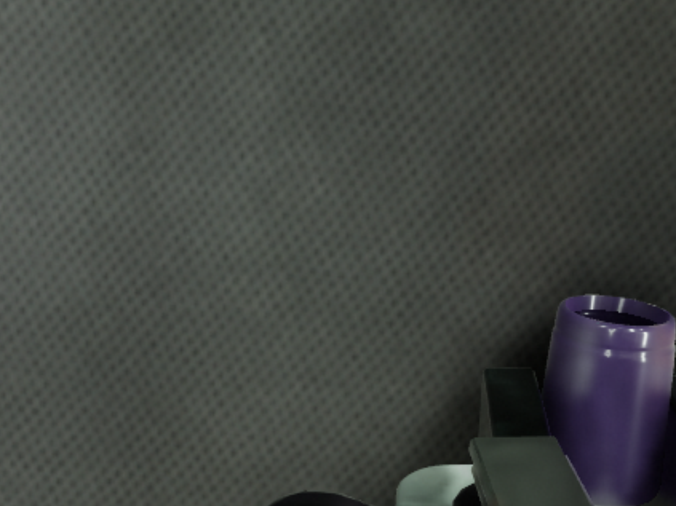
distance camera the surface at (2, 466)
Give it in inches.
7.3 in
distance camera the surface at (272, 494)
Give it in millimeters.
184 mm
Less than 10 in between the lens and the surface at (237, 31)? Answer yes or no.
yes
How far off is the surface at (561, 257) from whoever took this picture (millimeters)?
172 mm
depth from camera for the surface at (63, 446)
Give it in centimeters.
18.4 cm
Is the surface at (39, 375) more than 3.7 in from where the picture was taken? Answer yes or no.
yes
